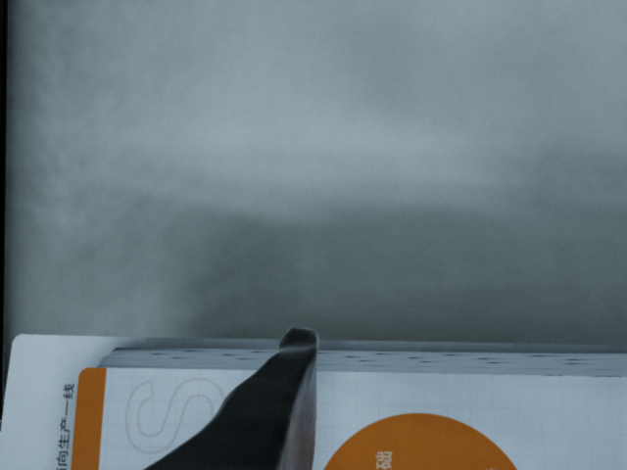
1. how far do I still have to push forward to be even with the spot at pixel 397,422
About 1.0 centimeters, forward only.
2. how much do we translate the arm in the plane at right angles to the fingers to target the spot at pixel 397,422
Jog 3.3 centimeters to the left and 2.1 centimeters down.
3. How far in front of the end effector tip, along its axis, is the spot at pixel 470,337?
The spot at pixel 470,337 is 8.8 centimeters ahead.
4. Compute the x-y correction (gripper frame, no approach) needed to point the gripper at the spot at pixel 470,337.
To line the gripper up with the spot at pixel 470,337 in its own frame, it should move 0.1 centimeters to the right and 4.4 centimeters down.
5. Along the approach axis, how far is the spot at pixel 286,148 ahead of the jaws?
About 12.5 centimeters along the axis.
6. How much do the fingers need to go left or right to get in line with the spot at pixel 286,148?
Looks like 7.0 centimeters to the left.
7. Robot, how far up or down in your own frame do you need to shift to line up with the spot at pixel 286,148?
That's 1.7 centimeters up, gripper frame.
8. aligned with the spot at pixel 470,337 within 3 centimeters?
No.
